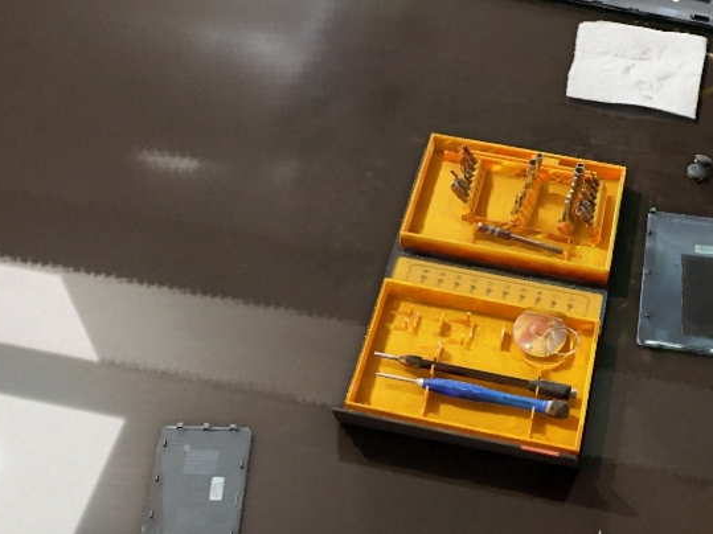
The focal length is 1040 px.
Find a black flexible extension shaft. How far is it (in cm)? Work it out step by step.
Position in the image: (549, 390)
Edges: (374, 354), (576, 394)
Apparent size = √((576 − 374)² + (394 − 354)²) = 206 px
Real size ≈ 13.2 cm
Distance from the camera = focal length × real size ÷ apparent size = 1040 × 13.2 ÷ 206 = 66.6 cm
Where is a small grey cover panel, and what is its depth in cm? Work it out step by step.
Position in the image: (209, 498)
Edges: (150, 483), (243, 496)
Apparent size = √((243 − 150)² + (496 − 483)²) = 94 px
Real size ≈ 5.7 cm
Distance from the camera = focal length × real size ÷ apparent size = 1040 × 5.7 ÷ 94 = 63.1 cm
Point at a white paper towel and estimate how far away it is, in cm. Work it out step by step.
Position in the image: (619, 60)
Edges: (574, 56), (701, 78)
Apparent size = √((701 − 574)² + (78 − 56)²) = 129 px
Real size ≈ 10.3 cm
Distance from the camera = focal length × real size ÷ apparent size = 1040 × 10.3 ÷ 129 = 83.0 cm
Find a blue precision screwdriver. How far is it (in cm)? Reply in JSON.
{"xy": [484, 397], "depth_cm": 64.8}
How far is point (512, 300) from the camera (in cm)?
70.6
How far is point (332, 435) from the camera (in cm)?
64.9
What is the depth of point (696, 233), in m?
0.747
